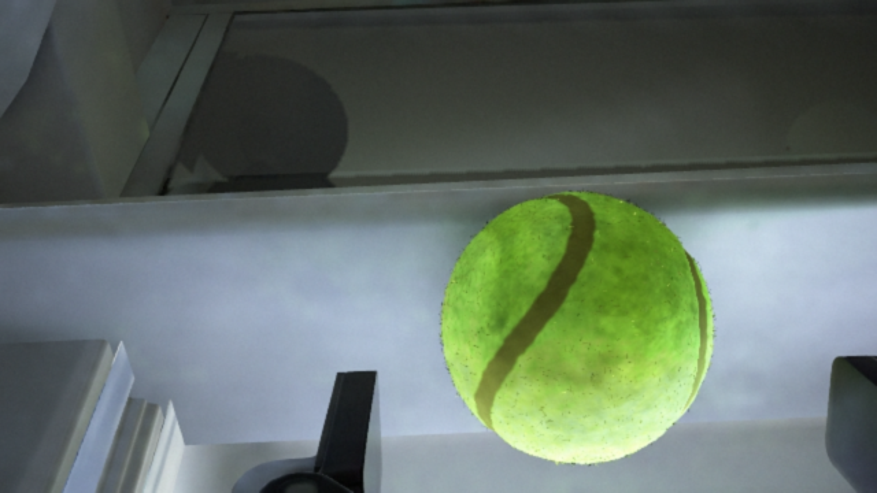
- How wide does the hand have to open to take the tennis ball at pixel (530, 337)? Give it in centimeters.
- My estimate is 6.0 cm.
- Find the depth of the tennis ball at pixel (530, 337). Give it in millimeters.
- I'd say 172 mm.
